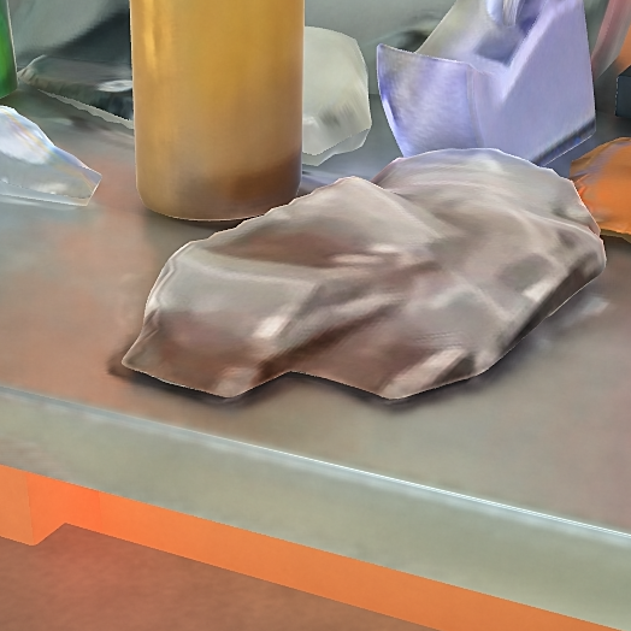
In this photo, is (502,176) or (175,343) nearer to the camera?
(175,343)

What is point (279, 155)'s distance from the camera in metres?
0.744

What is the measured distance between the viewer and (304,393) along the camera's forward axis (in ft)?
1.878

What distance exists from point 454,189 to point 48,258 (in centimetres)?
20.1

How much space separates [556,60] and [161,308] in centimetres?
31.1

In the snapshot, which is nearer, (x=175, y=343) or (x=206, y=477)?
(x=206, y=477)

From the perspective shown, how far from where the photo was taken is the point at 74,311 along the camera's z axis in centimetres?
64.9

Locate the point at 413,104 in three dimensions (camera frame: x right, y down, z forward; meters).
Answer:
(0.051, -0.109, 0.748)

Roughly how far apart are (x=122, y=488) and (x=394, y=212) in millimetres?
186

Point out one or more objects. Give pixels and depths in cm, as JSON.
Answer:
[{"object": "purple tape dispenser", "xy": [493, 72], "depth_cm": 76.4}]

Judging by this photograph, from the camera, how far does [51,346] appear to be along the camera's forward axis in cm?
61.6

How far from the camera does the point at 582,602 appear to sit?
1.628 ft

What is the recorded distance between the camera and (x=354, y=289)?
613mm

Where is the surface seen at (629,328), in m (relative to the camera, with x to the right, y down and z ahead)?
(0.134, 0.005, 0.622)

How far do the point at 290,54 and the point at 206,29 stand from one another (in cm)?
4.9

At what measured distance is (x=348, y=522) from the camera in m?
0.529

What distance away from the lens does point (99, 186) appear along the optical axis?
80.4 centimetres
